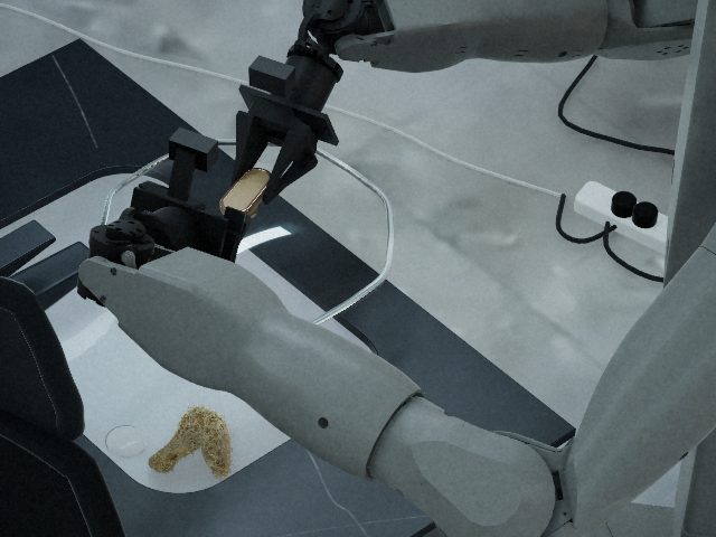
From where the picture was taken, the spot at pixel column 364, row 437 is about 241 cm away.
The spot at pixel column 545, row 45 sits 298 cm from the camera.
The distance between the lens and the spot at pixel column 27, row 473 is 244 cm.
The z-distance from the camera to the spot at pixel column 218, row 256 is 264 cm.
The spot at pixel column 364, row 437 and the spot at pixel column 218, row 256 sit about 32 cm from each other.
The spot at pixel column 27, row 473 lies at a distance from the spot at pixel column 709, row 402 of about 61 cm.
